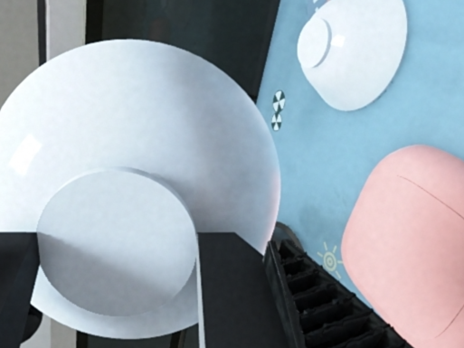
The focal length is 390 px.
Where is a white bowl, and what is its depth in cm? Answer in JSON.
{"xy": [357, 24], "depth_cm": 30.1}
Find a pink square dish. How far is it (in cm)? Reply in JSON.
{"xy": [446, 243], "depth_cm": 23.5}
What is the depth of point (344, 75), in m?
0.316
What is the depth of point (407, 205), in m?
0.261
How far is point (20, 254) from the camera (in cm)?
8.7
